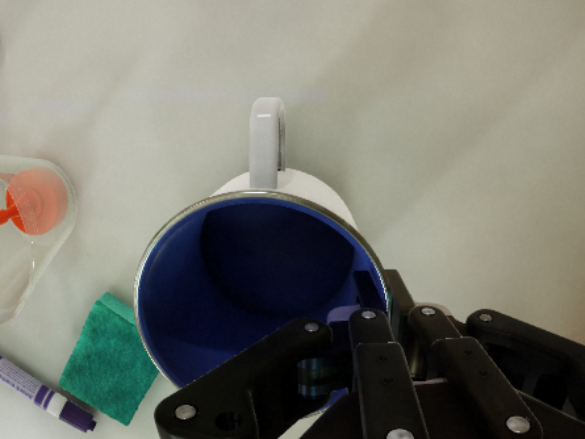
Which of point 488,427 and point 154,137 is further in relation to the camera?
point 154,137

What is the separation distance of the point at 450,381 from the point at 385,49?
187 millimetres

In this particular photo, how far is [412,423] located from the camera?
70mm

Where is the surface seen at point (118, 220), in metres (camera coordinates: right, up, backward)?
(-0.106, 0.001, -0.240)

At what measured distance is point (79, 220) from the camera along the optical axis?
0.239 metres

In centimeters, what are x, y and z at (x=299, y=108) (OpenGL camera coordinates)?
(0.3, 6.2, -22.6)

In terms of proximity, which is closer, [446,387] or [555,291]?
[446,387]

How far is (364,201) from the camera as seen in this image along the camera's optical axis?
0.240 meters

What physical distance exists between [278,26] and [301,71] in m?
0.029

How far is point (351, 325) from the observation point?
118 millimetres

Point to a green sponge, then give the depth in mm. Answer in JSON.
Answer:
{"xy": [125, 371], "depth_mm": 243}

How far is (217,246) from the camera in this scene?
22.9cm

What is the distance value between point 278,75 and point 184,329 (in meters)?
0.141

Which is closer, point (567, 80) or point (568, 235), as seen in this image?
point (567, 80)

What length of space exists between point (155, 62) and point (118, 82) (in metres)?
0.025

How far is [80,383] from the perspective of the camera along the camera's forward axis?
0.246 m

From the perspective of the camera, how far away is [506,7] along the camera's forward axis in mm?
209

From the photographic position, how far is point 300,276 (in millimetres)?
231
